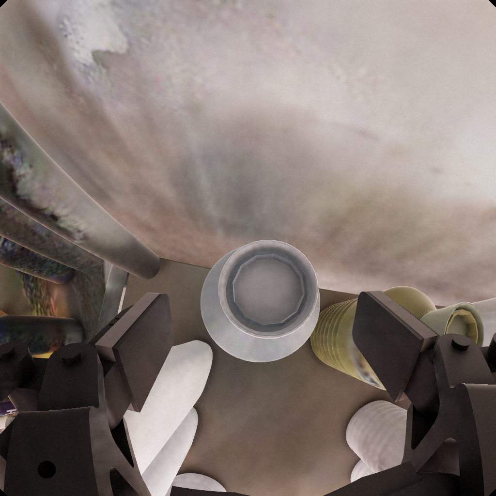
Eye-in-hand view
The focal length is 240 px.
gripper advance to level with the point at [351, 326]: 3.0 in
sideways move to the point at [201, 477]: 2.7 in to the left
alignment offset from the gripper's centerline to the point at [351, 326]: 3.0 in to the right / 2.1 in down
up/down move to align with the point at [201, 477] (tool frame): 12.1 in down
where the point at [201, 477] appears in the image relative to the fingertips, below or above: below
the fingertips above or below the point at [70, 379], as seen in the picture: above
